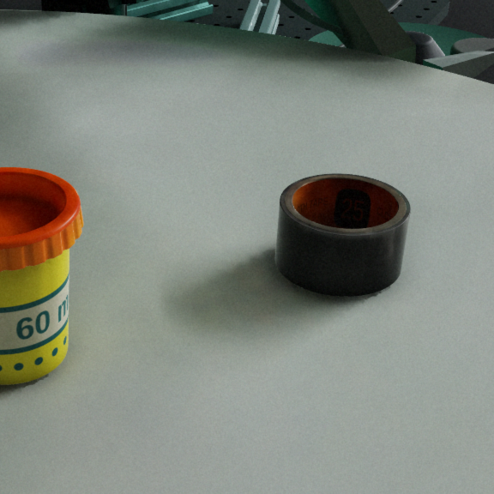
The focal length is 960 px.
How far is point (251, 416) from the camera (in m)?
0.285
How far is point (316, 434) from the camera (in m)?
0.278
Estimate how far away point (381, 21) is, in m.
0.543
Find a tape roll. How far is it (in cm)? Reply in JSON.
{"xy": [334, 230], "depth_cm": 32.6}
